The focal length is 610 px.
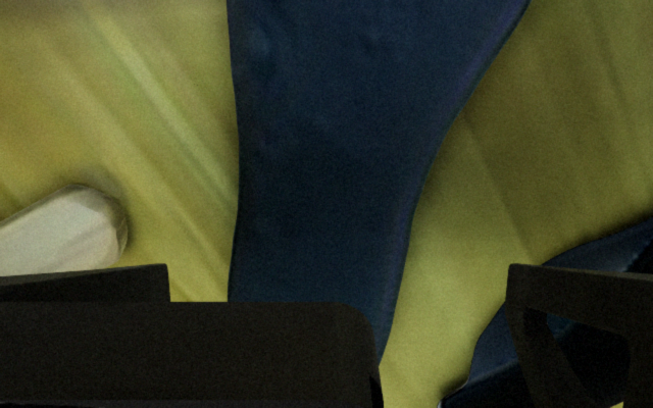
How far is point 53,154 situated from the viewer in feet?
0.641

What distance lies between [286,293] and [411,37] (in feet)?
0.325

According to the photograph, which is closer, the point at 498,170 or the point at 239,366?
the point at 239,366

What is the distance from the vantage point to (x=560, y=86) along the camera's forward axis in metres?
0.184

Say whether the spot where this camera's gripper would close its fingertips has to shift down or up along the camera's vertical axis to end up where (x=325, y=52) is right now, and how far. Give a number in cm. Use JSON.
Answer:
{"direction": "up", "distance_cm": 6.5}

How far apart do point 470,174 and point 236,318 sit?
136mm

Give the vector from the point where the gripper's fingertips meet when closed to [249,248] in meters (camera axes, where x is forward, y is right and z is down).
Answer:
(0.044, -0.029, -0.007)

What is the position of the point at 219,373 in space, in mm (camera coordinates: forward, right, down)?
(69, -12, 19)

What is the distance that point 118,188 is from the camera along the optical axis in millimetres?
202

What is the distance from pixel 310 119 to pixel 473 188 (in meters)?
0.060

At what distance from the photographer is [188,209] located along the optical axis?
0.207 metres

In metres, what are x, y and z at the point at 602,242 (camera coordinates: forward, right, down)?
(0.209, 0.094, 0.013)

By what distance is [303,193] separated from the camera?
0.197 m

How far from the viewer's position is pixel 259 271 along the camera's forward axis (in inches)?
8.40

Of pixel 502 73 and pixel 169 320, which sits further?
pixel 502 73

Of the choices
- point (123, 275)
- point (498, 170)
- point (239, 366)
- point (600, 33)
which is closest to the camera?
point (239, 366)

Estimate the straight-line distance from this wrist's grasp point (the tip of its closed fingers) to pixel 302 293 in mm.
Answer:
57

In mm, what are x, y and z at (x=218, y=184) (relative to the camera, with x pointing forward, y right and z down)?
(202, -35, -7)

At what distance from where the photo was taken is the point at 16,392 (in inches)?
2.76

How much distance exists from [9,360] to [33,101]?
132mm

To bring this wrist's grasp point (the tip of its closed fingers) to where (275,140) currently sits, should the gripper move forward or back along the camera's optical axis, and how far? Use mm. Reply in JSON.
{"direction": "forward", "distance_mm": 23}

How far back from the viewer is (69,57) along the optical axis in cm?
17.9

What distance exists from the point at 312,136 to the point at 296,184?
0.69 inches

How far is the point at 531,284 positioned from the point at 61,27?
0.144 meters

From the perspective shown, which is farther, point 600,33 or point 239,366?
point 600,33

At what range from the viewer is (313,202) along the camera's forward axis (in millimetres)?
199

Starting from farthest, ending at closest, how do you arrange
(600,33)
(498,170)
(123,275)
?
(498,170) > (600,33) > (123,275)
